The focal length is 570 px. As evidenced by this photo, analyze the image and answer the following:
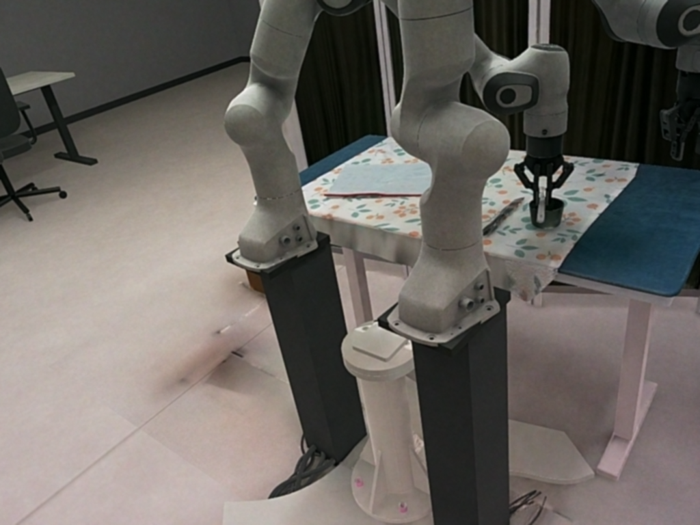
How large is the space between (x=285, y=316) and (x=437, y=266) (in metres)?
0.599

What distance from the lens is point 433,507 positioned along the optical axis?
4.746 feet

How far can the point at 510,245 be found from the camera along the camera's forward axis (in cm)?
128.2

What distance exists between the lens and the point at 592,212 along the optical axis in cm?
135.6

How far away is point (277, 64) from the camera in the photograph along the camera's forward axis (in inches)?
45.86

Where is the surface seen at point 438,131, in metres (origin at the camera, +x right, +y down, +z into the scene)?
(0.138, -0.204, 0.887)

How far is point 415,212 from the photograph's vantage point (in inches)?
58.80

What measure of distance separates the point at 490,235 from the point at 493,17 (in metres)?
0.874

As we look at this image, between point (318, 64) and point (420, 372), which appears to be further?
point (318, 64)

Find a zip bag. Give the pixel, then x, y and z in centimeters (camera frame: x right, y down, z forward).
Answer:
[400, 180], at (14.8, -24.3, 167.7)

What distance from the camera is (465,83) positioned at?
1.981 m

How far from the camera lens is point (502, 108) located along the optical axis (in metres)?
1.162

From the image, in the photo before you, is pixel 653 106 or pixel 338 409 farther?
pixel 653 106

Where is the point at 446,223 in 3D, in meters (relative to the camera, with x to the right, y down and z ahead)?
(0.167, -0.067, 0.983)

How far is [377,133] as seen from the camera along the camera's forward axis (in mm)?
2268

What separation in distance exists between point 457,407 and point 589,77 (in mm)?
1189

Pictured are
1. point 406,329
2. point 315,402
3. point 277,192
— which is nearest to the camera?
point 406,329

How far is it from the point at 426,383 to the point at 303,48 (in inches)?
29.35
